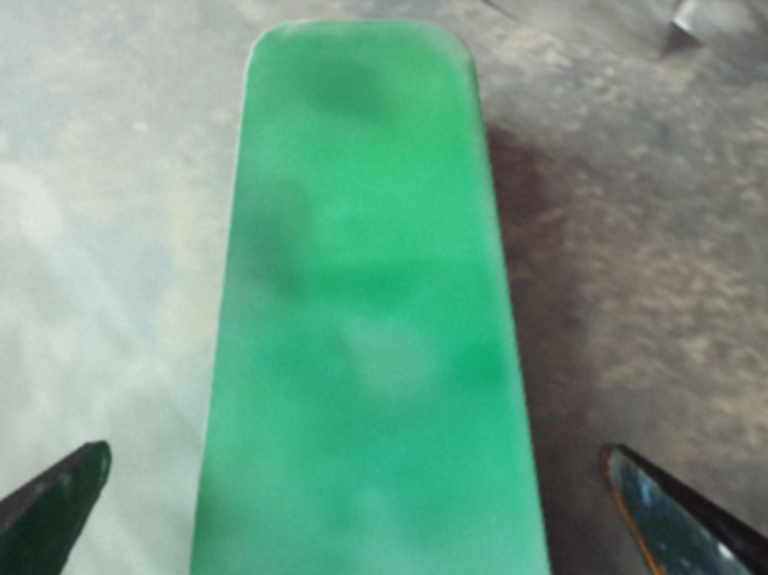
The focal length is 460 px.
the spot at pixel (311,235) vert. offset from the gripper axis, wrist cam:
up: 1.2 inches
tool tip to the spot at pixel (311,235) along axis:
0.8 inches
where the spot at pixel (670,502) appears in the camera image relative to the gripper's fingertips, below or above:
below
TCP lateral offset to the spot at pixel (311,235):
left: 0.3 inches
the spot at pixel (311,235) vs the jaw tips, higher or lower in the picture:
higher
